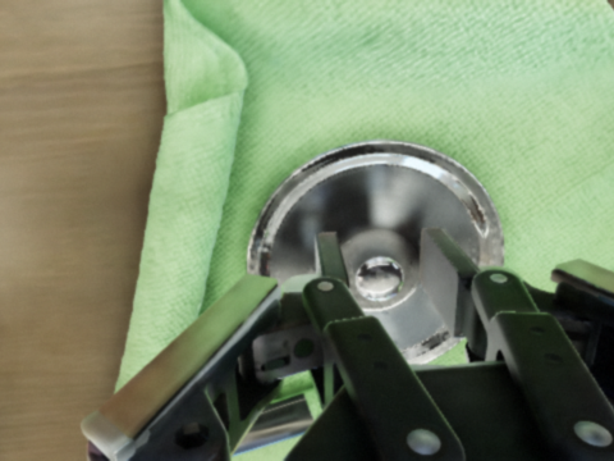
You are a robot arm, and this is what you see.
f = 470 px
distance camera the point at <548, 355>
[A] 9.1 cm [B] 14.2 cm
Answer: [A]
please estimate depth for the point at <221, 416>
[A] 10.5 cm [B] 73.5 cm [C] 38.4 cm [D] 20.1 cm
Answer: [A]
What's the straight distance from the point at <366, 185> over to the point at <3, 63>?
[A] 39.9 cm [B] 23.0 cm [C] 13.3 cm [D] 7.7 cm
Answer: [C]
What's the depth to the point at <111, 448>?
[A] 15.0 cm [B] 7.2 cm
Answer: [B]
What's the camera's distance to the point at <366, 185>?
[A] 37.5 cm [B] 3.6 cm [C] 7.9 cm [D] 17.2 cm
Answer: [D]
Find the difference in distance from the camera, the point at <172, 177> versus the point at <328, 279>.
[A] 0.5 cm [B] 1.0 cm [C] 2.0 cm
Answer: [C]
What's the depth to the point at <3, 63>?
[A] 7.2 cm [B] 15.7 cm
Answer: [B]
